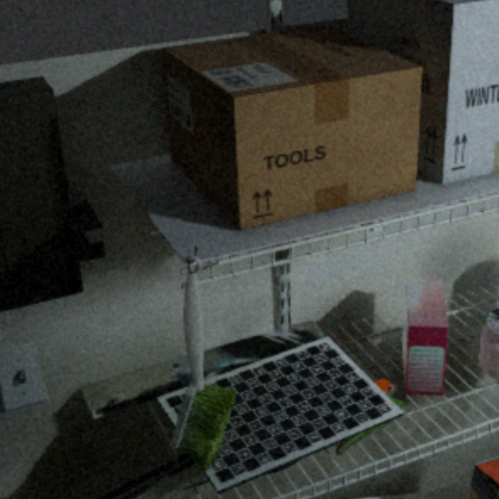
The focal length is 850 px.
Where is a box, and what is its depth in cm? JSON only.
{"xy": [285, 100], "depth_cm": 97.0}
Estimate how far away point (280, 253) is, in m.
1.392
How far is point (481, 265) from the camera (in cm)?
162.2
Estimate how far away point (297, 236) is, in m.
0.999
